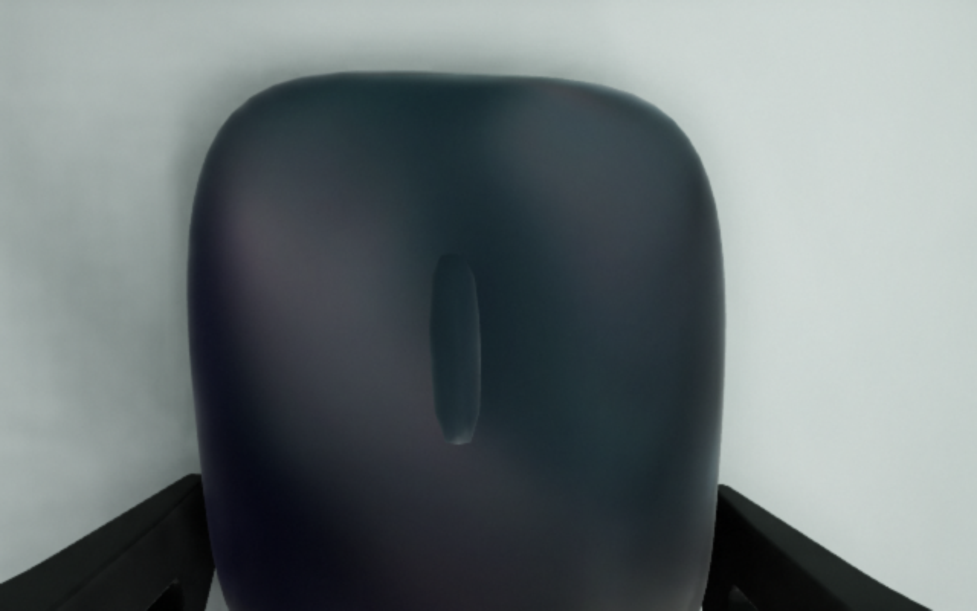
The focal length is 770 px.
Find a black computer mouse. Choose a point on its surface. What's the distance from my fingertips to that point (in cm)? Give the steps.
Where the fingertips would meet: at (460, 512), depth ~ 11.3 cm
Black computer mouse: at (565, 333), depth ~ 8.0 cm
Forward = object depth - fingertip depth = 8.0 - 11.3 = -3.3 cm
Right of the fingertips ~ 1.2 cm
Down from the fingertips ~ -2.8 cm
Total distance = sqrt(forward**2 + right**2 + down**2) = sqrt((-3.3)**2 + 1.2**2 + (-2.8)**2) = 4.5 cm
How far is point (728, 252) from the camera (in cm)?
10.9
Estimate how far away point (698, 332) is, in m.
0.087
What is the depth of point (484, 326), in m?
0.080
